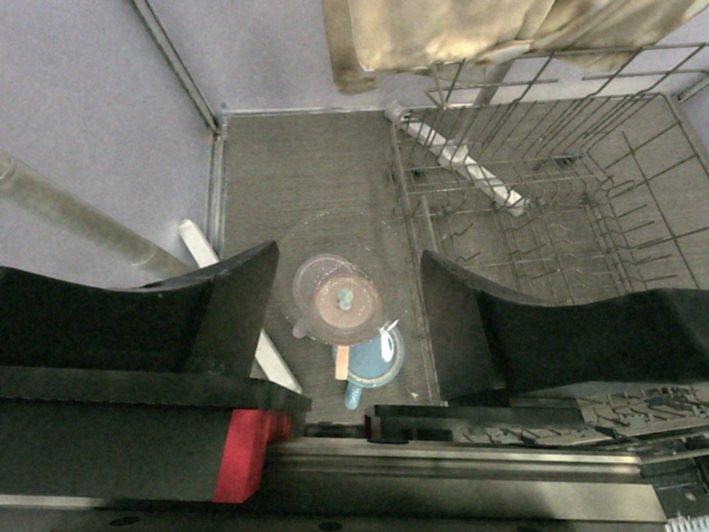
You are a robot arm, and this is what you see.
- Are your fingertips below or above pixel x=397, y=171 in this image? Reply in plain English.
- In the image, the fingertips are below pixel x=397, y=171.
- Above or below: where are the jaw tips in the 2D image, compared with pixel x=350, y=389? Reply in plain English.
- In the 2D image, the jaw tips are above pixel x=350, y=389.
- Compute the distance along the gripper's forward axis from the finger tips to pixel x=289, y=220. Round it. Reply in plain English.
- In the pointing direction, the distance still to close between the jaws and pixel x=289, y=220 is 25cm.
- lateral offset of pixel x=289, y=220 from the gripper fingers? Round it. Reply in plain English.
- To be in line with pixel x=289, y=220, the fingertips should slide 13cm left.
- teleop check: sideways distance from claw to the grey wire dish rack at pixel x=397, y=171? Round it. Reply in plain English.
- Taken left-right from the claw, the grey wire dish rack at pixel x=397, y=171 is located 6cm right.
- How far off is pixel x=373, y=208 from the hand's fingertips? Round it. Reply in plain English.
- Straight-line range from the fingertips to pixel x=373, y=208: 39cm.
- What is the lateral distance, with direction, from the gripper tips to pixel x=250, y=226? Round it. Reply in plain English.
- In the left-right direction, pixel x=250, y=226 is displaced from the claw by 21cm left.
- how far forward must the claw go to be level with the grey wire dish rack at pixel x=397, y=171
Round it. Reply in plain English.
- Depth-wise, along the approach, the grey wire dish rack at pixel x=397, y=171 lies in front of the fingers by 24cm.
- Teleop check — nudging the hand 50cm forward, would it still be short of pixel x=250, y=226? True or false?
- False
